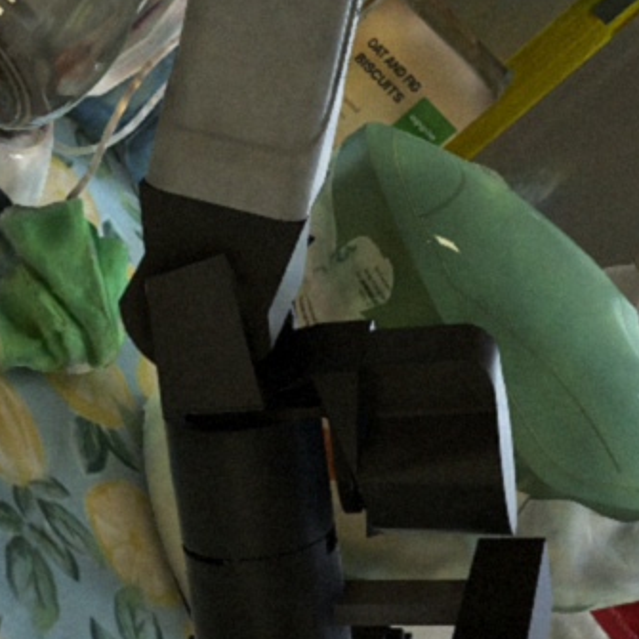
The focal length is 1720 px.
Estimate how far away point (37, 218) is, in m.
0.947
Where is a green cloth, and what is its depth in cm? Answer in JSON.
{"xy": [54, 327], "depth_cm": 93.3}
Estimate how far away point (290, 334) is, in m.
0.622
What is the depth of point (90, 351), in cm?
95.3
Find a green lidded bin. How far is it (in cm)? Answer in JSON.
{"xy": [632, 456], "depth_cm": 80.7}
